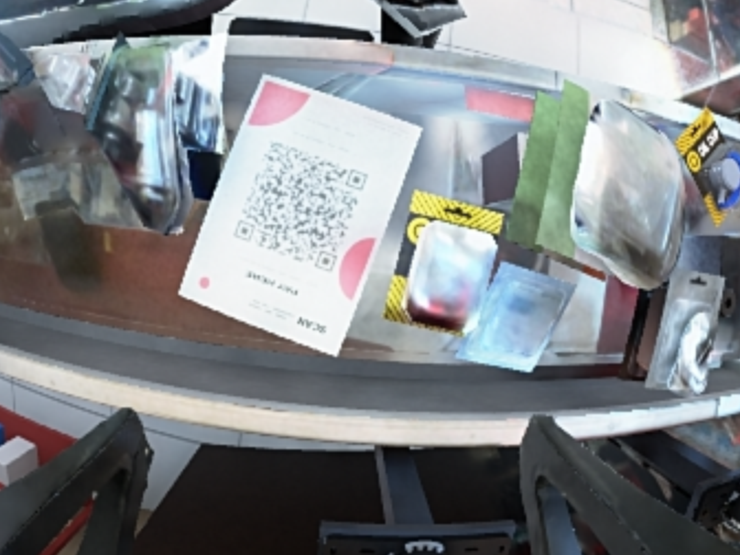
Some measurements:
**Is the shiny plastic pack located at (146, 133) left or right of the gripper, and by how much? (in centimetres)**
16.6 to the left

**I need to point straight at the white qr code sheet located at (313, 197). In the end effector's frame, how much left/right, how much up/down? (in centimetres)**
2.5 to the left and 6.1 down

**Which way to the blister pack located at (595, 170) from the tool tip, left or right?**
right

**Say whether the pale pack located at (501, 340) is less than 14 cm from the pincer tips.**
no

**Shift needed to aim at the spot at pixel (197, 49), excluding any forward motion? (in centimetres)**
13.1 to the left and 7.1 up

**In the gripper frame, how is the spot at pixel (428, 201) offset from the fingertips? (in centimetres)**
7.7 to the right, 6.5 down and 29.9 forward

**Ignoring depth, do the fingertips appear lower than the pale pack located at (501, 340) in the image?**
yes

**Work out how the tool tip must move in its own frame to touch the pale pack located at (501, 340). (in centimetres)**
14.1 to the right, 16.5 down and 22.4 forward

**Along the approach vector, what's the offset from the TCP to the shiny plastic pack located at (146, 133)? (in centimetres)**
28.0

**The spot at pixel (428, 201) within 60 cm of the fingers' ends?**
yes

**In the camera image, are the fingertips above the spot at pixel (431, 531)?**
yes

